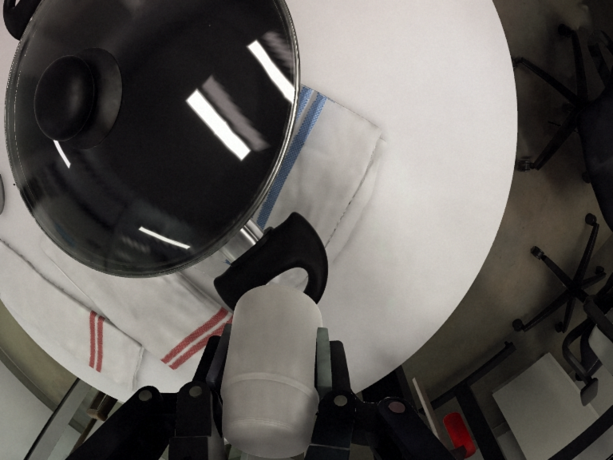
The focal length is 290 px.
what is distance of the small white bottle near 272,350 to the camera
(in inches)
Answer: 3.9in
Quick one: depth of the white towel near 87,325? (in inches)
Answer: 13.0in
Estimate, in the real 3D scene, the distance from point 113,109 to point 111,386. (in inches)
Answer: 19.8in
The lid near 144,183 from point 531,117, distance? (in inches)
Answer: 50.4in
So how much further back is the desk chair near 592,358 than point 306,288, then? (in inches)
Answer: 20.1in
